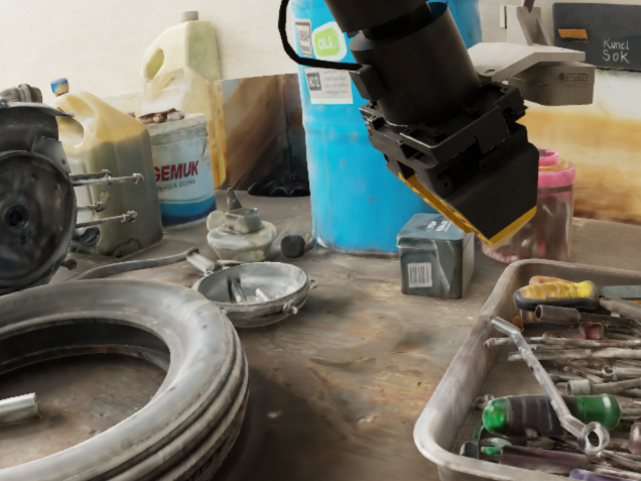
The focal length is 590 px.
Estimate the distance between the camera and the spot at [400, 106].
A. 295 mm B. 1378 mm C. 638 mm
A
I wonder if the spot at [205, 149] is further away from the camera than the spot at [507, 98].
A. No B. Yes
B
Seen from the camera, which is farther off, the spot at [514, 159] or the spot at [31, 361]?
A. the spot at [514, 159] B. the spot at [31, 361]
B
